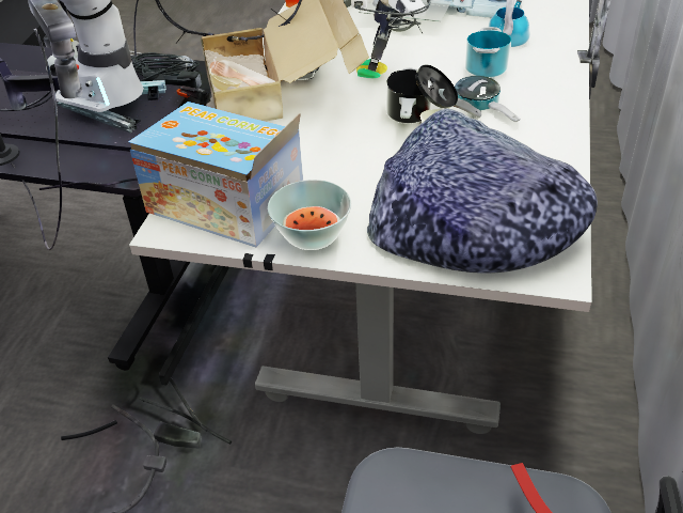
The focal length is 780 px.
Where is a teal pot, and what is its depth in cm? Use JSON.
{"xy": [492, 58], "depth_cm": 198.6}
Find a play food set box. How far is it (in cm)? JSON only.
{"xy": [201, 159], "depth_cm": 149.2}
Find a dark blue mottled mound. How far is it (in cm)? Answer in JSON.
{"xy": [435, 181], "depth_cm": 146.3}
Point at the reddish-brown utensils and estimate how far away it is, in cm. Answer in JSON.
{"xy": [235, 71], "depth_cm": 190.7}
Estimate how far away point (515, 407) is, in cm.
219.1
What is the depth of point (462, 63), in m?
2.09
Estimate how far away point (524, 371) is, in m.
2.29
